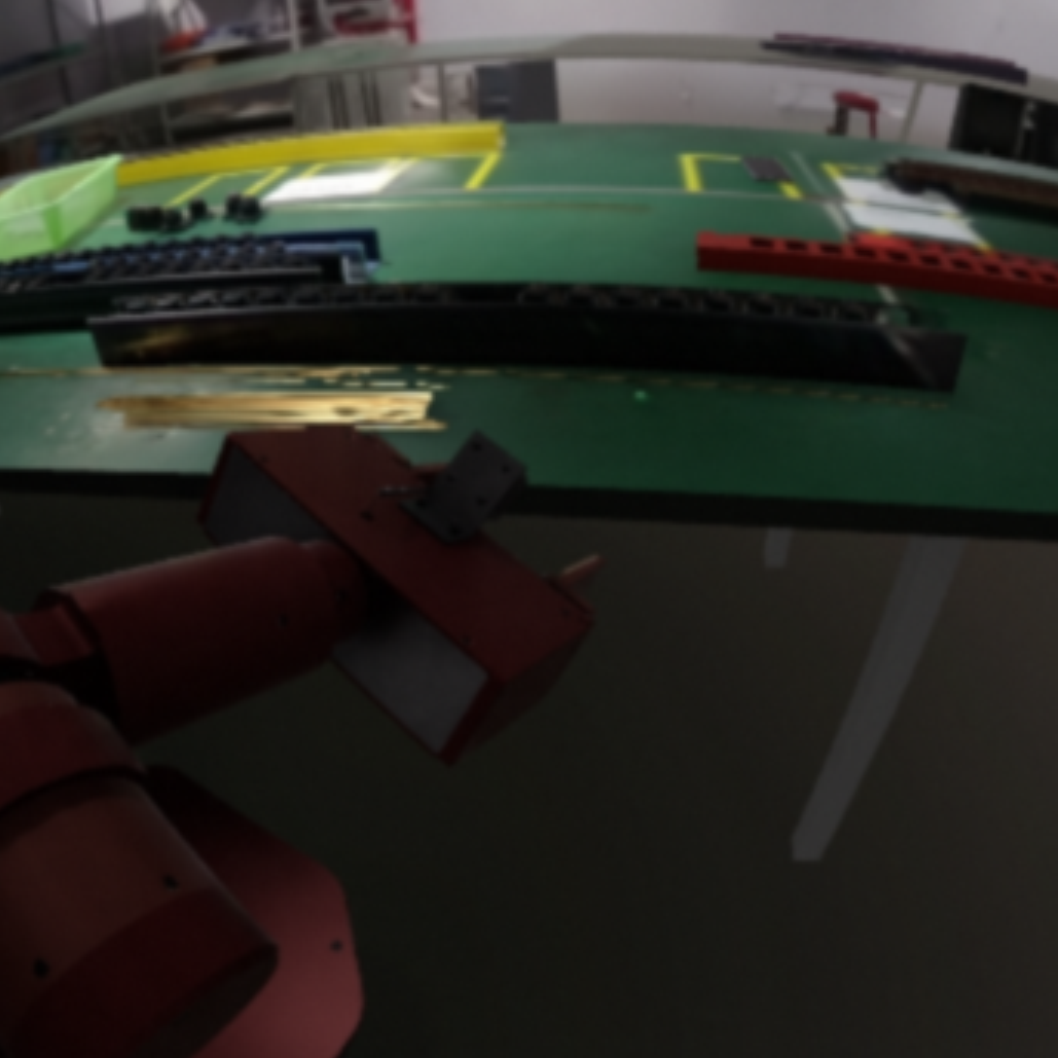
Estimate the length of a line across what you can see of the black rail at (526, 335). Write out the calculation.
True span: about 8.1 cm
Edges: (526, 367), (528, 281)
Span in pixels = sqrt((528 - 526)^2 + (367 - 281)^2) = 86 px
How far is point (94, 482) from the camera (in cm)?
64.8
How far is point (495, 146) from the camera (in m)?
1.44
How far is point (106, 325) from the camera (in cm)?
75.8
